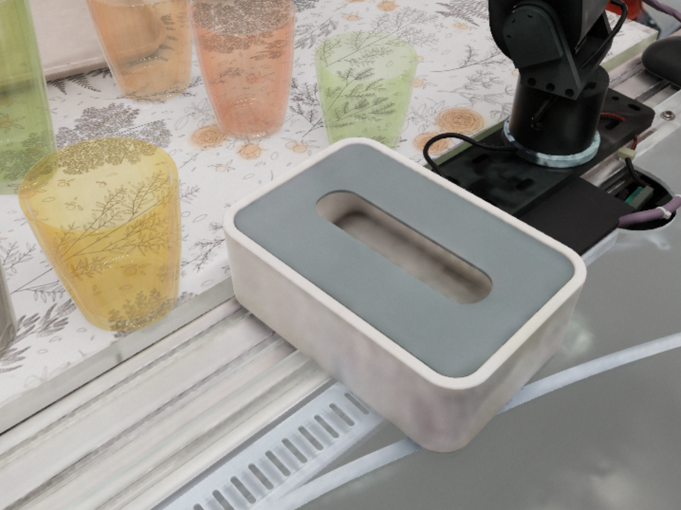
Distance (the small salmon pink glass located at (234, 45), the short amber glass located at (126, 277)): 19.8 cm
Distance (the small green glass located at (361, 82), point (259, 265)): 16.7 cm
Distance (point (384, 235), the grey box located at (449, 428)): 17.0 cm
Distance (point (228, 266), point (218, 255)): 1.3 cm
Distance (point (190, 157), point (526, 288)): 29.6 cm
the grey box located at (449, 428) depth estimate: 37.3 cm
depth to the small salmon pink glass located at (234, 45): 52.2 cm
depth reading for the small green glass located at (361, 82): 51.1 cm
